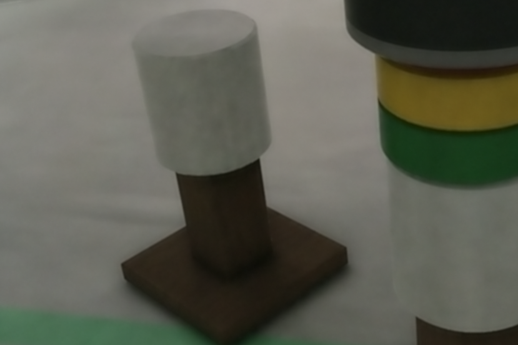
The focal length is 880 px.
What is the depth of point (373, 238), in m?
0.338
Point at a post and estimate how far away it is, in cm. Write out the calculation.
Location: (220, 280)
Edge pixels: (141, 29), (260, 324)
Span in the image = √((260 - 141)² + (324 - 29)²) = 318 px
True span ≈ 10.5 cm
Depth = focal length · true span / span in the image = 880 · 10.5 / 318 = 29.1 cm
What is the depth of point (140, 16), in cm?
57.1
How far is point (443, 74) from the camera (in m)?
0.176
